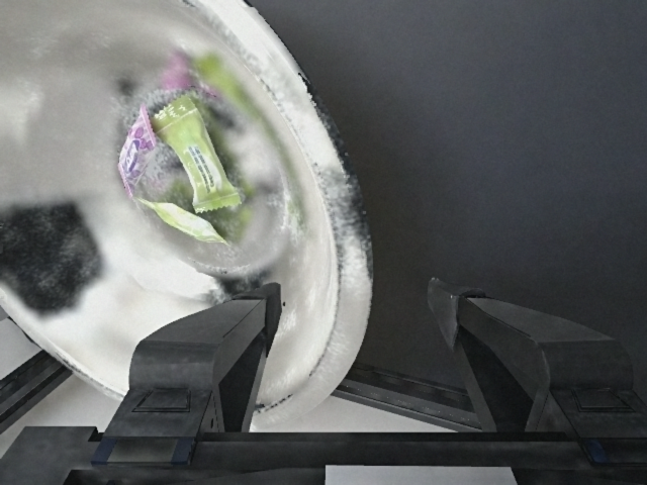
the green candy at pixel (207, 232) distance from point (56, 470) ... 18 cm
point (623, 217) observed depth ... 19 cm
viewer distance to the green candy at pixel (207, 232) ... 25 cm
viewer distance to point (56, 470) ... 8 cm
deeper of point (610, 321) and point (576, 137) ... point (610, 321)
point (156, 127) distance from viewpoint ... 24 cm
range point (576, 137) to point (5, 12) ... 25 cm
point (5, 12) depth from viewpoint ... 18 cm
